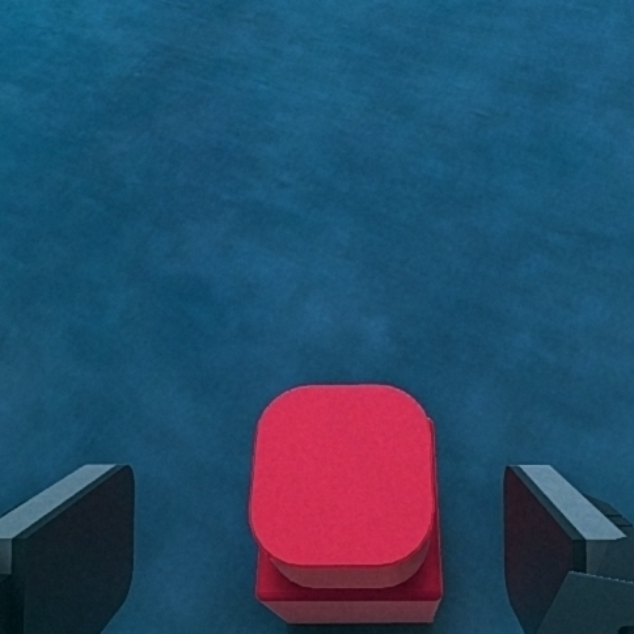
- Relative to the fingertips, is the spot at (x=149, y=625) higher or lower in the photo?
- Lower
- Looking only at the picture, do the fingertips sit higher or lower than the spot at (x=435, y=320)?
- Lower
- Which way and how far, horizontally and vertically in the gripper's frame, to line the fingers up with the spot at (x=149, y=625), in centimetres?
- Left by 3.8 centimeters, down by 3.2 centimeters
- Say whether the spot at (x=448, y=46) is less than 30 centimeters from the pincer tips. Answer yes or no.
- Yes
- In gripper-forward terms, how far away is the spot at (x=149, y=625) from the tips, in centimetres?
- Roughly 3.4 centimeters
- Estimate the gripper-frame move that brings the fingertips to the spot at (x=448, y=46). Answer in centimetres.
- Right by 3.7 centimeters, up by 12.3 centimeters, forward by 12.2 centimeters
